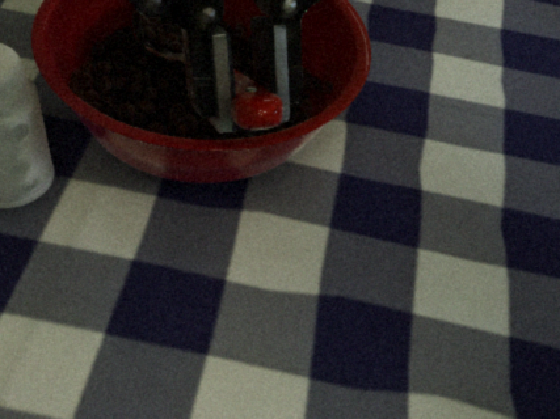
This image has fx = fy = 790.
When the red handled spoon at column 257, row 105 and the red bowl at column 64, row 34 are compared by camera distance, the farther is the red bowl.
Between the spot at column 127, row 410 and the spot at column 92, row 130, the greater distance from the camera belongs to the spot at column 92, row 130.
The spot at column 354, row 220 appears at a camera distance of 39 centimeters.
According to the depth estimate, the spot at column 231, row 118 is 29 centimeters from the camera.
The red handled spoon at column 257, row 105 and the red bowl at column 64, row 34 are 17 centimeters apart.
